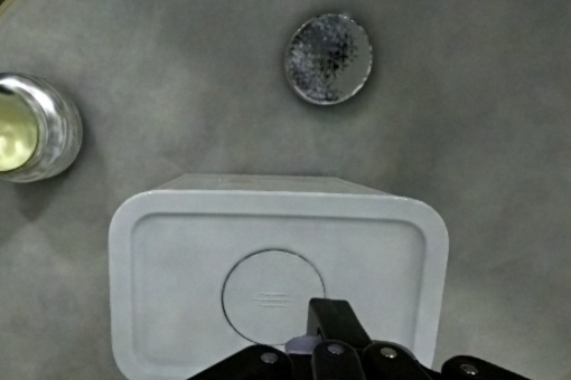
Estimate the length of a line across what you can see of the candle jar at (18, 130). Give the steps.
Actual size ≈ 7.7 cm
Edge pixels: (18, 72), (18, 181)
Size in the image = 181 - 72 = 109 px
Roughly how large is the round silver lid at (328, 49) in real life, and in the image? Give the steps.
Actual size ≈ 6.4 cm
Edge pixels: (328, 13), (328, 105)
Size in the image = 105 - 13 = 92 px
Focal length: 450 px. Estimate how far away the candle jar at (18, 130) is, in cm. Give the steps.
Distance = focal length × actual size / size in the image = 450 × 7.7 / 109 = 31.8 cm
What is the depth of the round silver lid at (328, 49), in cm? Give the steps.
Distance = focal length × actual size / size in the image = 450 × 6.4 / 92 = 31.3 cm
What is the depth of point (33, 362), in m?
0.41
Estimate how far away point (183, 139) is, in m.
0.36
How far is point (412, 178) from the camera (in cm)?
36.3
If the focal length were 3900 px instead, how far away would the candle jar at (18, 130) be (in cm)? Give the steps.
Distance = focal length × actual size / size in the image = 3900 × 7.7 / 109 = 275.5 cm
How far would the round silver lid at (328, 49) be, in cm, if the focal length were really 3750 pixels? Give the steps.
Distance = focal length × actual size / size in the image = 3750 × 6.4 / 92 = 260.9 cm
